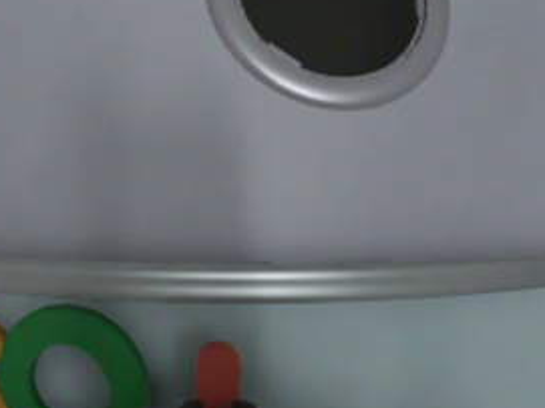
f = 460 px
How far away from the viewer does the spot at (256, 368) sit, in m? The depth is 0.107m.
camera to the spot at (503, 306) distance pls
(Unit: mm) Estimated at 116mm.
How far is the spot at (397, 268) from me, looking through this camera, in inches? Looks like 4.3in.
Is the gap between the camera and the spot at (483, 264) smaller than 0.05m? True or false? false
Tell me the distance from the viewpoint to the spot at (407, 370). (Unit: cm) About 11.3cm.
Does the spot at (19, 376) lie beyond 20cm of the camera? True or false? false
